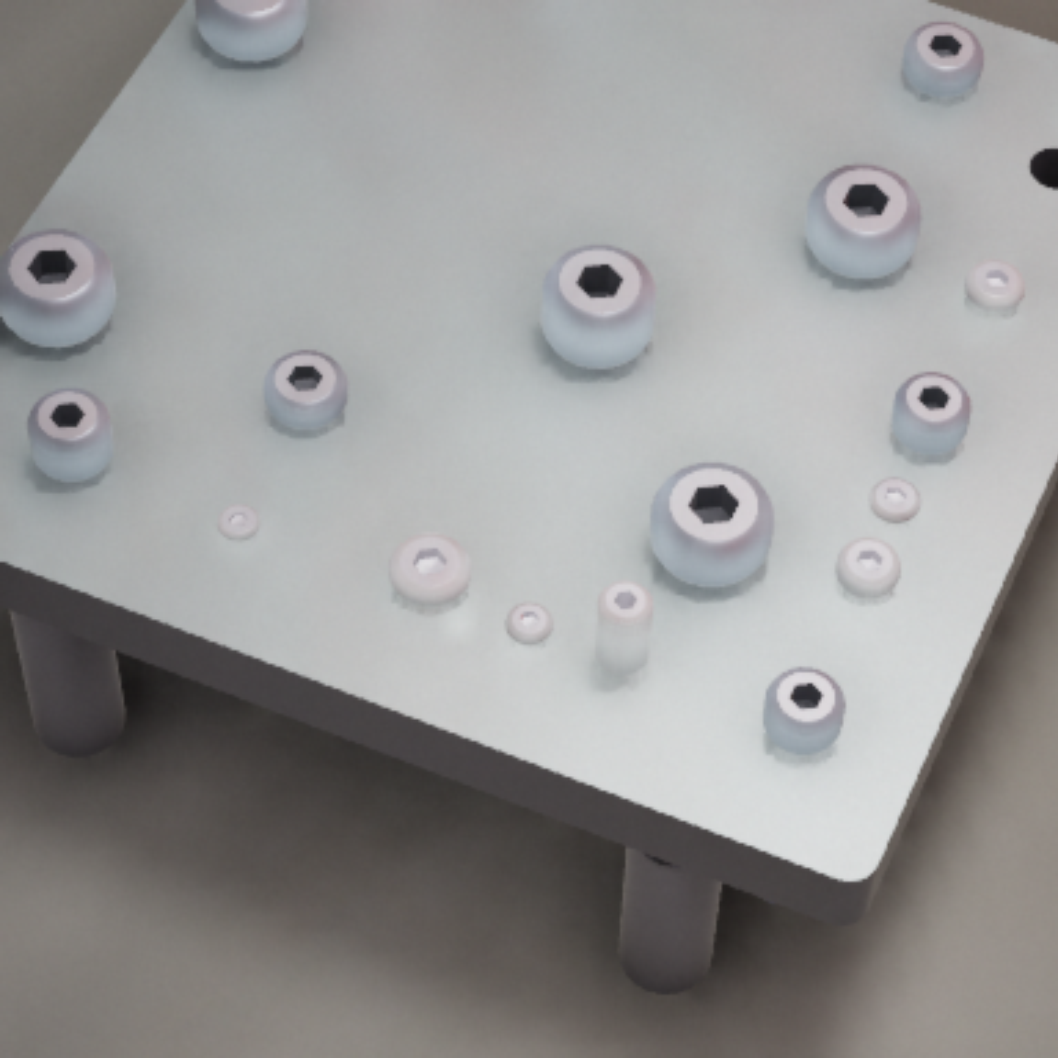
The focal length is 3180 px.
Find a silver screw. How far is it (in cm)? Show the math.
Pixel: (585, 282)
Opposite edges: (597, 245), (597, 368)
Apparent span = 368 - 245 = 123 px
Actual span ≈ 1.3 cm
Depth = focal length · actual span / apparent span = 3180 · 1.3 / 123 = 33.6 cm
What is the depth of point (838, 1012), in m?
0.339
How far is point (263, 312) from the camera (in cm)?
33.9
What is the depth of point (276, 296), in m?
0.340
